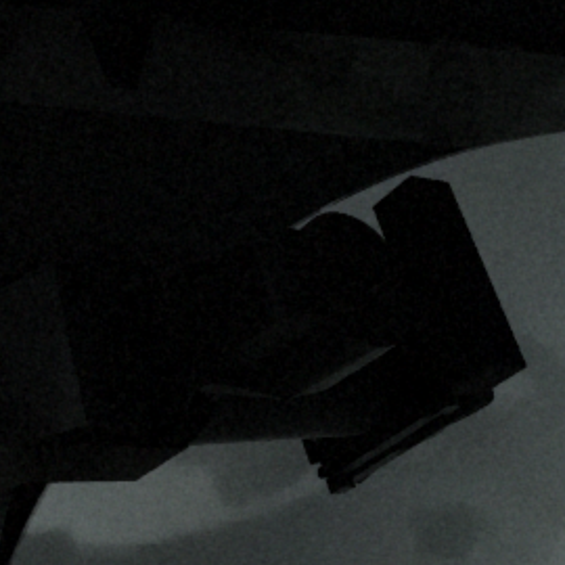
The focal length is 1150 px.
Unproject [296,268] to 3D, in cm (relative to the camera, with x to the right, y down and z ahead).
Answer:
(0.5, -0.5, 40.9)

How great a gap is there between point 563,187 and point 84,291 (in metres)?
0.487

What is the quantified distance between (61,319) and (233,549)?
366mm

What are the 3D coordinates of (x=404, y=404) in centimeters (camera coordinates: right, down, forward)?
(5.6, 5.5, 51.7)

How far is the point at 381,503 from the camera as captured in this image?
2.456 ft

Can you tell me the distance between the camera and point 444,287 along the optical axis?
18.20 inches

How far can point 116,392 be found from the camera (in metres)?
0.417

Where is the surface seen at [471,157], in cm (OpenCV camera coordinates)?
(14.0, -9.2, 84.0)

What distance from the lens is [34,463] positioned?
0.437 m

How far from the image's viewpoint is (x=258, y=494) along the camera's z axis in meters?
0.759

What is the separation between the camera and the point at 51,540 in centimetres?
76.2

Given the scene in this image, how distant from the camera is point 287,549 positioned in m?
0.744

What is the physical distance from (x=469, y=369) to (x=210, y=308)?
4.17 inches

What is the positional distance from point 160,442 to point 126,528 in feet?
1.124

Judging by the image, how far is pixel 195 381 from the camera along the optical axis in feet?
1.415

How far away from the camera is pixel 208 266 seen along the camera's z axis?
44.7cm
